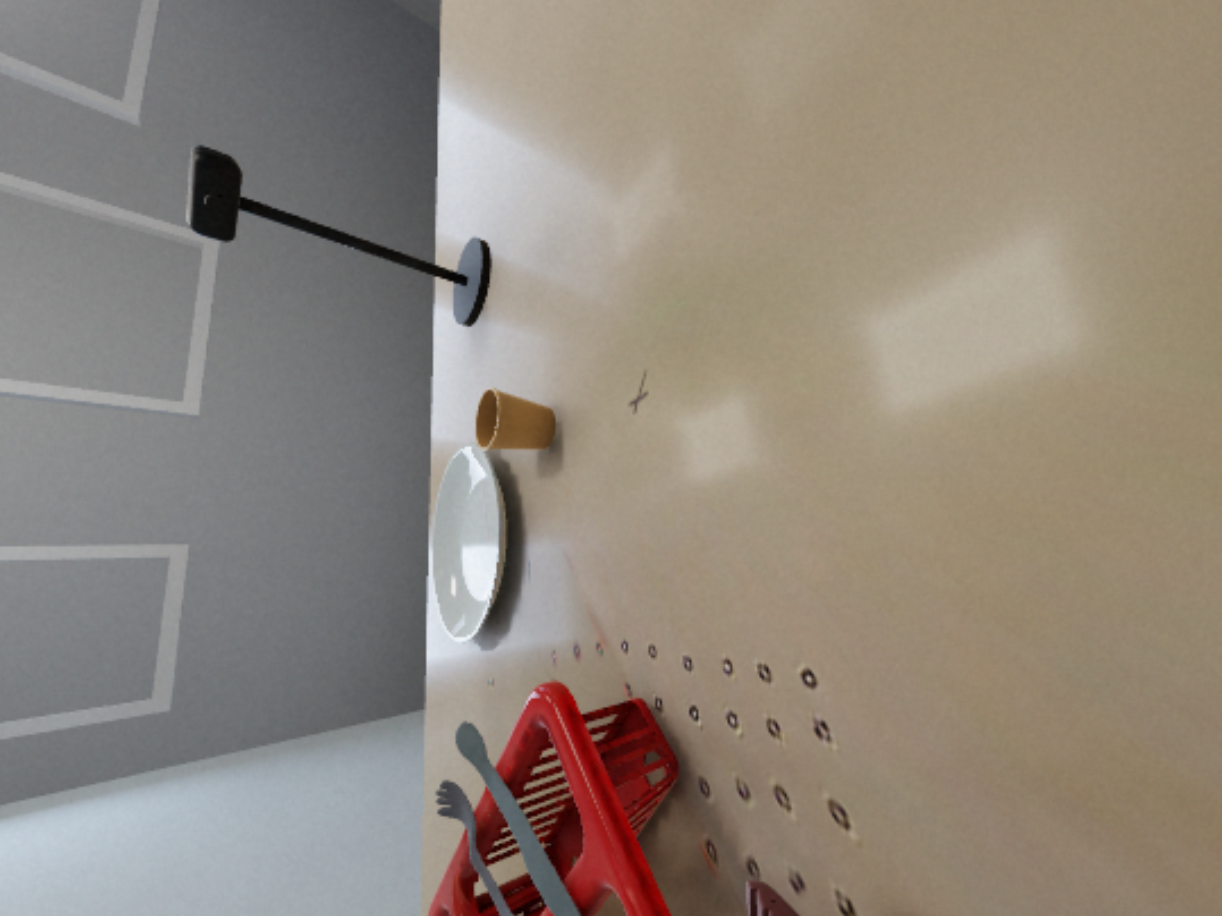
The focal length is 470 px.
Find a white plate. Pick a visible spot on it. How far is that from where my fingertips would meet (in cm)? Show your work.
Where the fingertips would meet: at (702, 883), depth ~ 14.9 cm
White plate: at (470, 490), depth ~ 51.5 cm
Ahead = object depth - fingertip depth = 51.5 - 14.9 = 36.6 cm
Right of the fingertips ~ -23.9 cm
Down from the fingertips ~ -12.2 cm
Straight-line distance = sqrt(ahead**2 + right**2 + down**2) = sqrt(36.6**2 + (-23.9)**2 + (-12.2)**2) = 45.4 cm
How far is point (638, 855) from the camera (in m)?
0.188
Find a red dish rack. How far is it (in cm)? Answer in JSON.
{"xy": [617, 858], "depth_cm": 18.6}
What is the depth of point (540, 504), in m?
0.399
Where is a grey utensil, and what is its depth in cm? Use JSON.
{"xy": [474, 740], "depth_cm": 28.3}
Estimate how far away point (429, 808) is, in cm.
55.7
